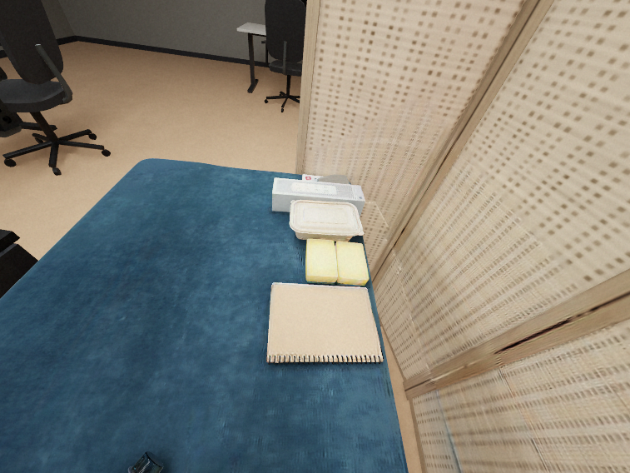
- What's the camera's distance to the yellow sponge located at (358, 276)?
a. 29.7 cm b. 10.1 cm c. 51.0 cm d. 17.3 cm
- c
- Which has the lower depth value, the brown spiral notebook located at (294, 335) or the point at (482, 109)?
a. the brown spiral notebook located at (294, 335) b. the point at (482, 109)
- a
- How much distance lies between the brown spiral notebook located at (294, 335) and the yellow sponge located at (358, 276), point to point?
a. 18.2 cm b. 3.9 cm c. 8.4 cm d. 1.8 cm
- a
